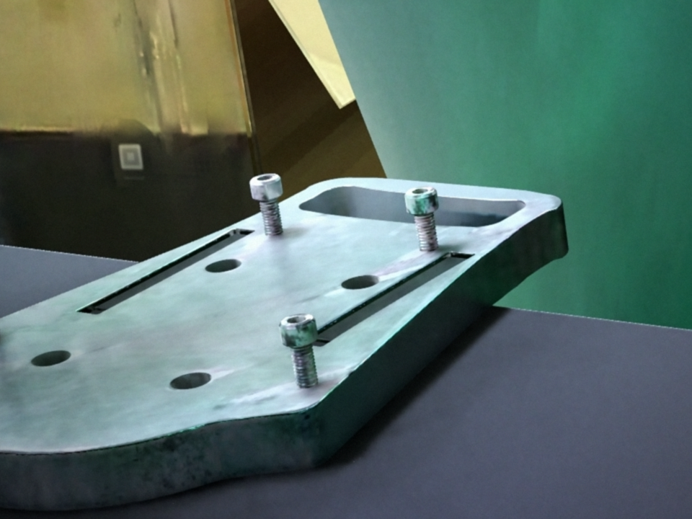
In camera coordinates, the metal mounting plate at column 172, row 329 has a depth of 0.90 metres.
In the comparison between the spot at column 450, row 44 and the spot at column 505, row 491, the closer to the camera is the spot at column 505, row 491.
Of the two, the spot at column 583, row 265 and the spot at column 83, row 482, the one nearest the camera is the spot at column 83, row 482.
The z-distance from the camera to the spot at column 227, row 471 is 0.82 metres.
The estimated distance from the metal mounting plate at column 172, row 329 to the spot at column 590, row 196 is 0.23 metres.
